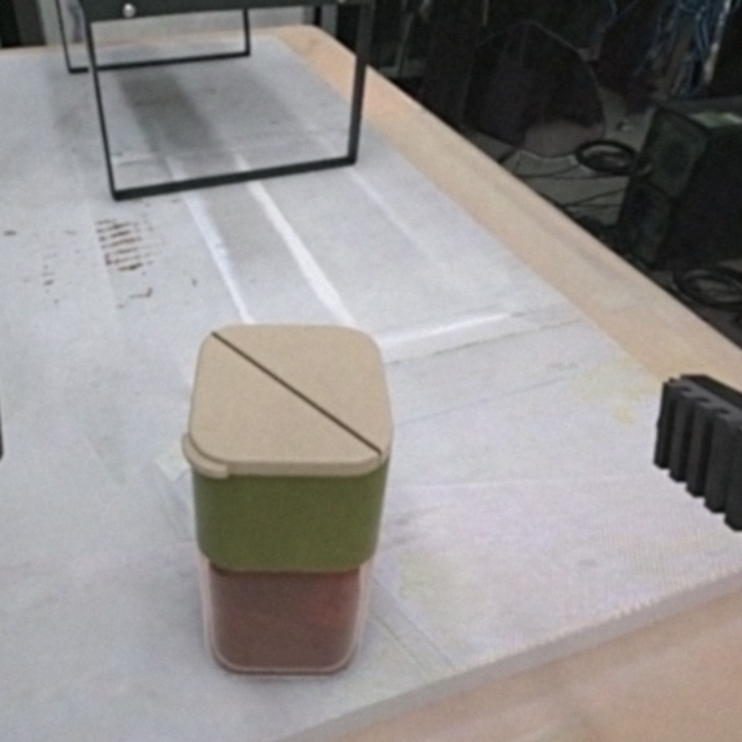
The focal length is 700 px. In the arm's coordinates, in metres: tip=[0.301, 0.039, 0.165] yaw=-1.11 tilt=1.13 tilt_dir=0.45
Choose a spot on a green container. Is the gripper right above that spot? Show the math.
Green container: at (247, 440)
Where the gripper would land: below the picture
Offset right in the picture ≈ -0.014 m
Offset up in the picture ≈ 0.063 m
Picture right, in the arm's axes = (cos(yaw), sin(yaw)) = (cos(-1.11), sin(-1.11)) = (0.445, -0.896)
Picture up, in the arm's axes = (-sin(yaw), cos(yaw)) = (0.896, 0.445)
Move = offset right * picture right + offset up * picture up = -0.014 * (0.445, -0.896) + 0.063 * (0.896, 0.445) = (0.050, 0.041) m
Goal = tip + move = (0.301, 0.039) + (0.050, 0.041) = (0.351, 0.080) m
Length of the move = sqrt(0.050^2 + 0.041^2) = 0.065 m
Lined up (within 0.02 m)? 0.065 >= 0.02, so no
